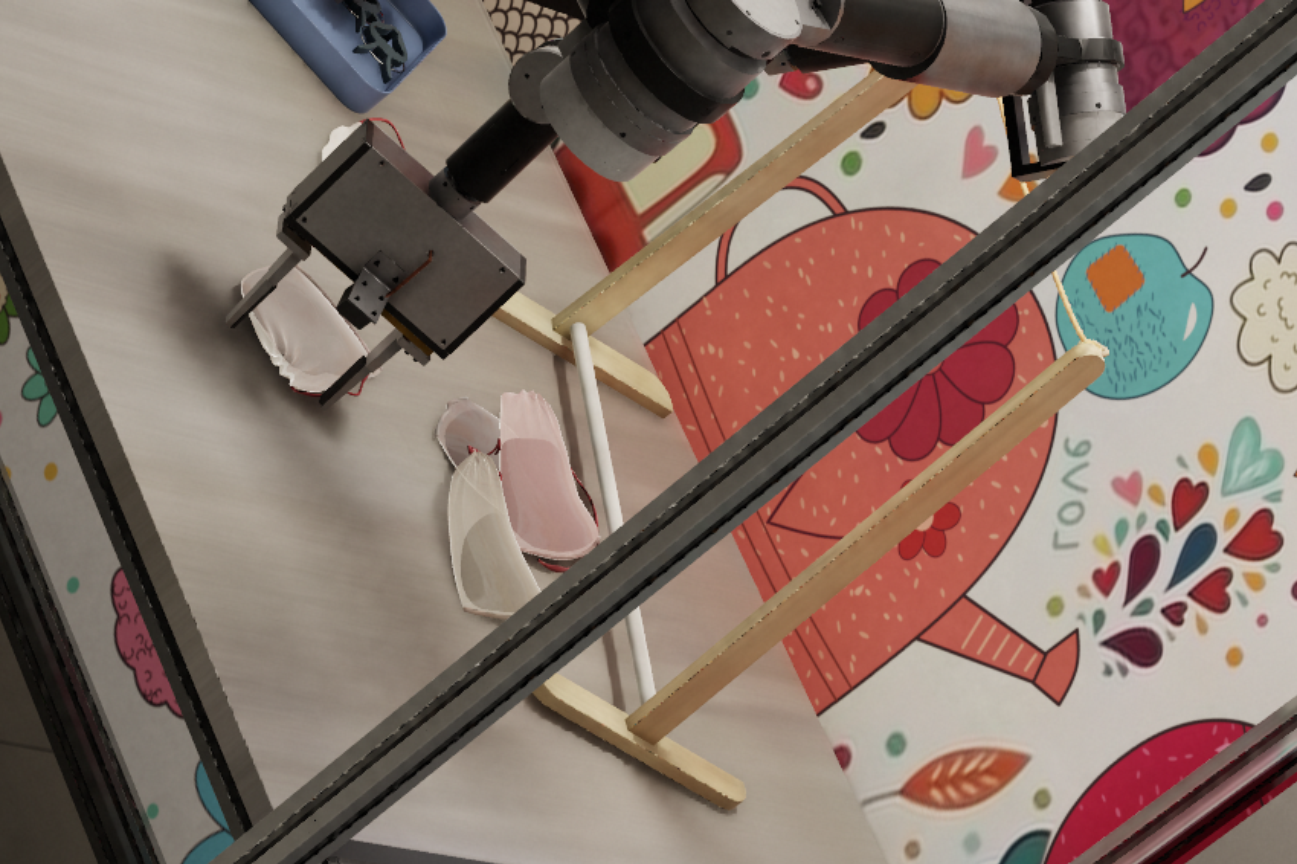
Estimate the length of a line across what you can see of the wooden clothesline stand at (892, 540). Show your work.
Actual span: about 44.7 cm
Edges: (628, 754), (1104, 370)
Span in the image = sqrt((1104 - 628)^2 + (754 - 370)^2) = 612 px
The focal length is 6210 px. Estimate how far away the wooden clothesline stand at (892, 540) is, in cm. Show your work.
Distance from the camera = focal length * actual span / span in the image = 6210 * 44.7 / 612 = 453.6 cm
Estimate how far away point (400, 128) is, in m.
4.737
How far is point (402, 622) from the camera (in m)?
4.287
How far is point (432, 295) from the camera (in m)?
4.313
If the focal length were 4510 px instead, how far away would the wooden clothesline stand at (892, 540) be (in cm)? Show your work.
Distance from the camera = focal length * actual span / span in the image = 4510 * 44.7 / 612 = 329.4 cm
